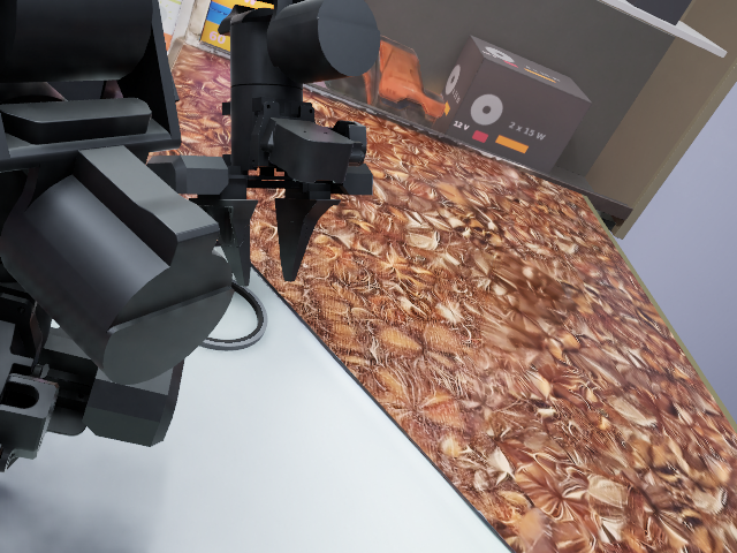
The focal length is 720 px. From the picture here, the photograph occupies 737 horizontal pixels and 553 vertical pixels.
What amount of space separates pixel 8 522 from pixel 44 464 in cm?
4.1

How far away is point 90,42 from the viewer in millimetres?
242

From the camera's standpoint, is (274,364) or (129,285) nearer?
(129,285)

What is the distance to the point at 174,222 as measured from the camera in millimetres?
229

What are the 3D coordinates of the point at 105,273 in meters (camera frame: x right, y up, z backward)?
(-0.084, 0.001, -0.229)

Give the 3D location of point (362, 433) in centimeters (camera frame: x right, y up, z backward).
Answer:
(-0.5, -11.8, -53.8)

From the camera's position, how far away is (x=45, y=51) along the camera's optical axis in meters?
0.231

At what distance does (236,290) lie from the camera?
1.998 feet

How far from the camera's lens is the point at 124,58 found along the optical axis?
0.259m

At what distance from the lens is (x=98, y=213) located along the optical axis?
239mm

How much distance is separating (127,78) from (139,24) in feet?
0.111

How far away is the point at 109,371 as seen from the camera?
0.239 m

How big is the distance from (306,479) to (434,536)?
0.096m

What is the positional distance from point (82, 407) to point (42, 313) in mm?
57

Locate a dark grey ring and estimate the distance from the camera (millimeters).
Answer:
(232,345), 548 millimeters

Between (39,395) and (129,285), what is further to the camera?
(39,395)

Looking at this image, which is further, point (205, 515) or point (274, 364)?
point (274, 364)

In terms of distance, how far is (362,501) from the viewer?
0.486m
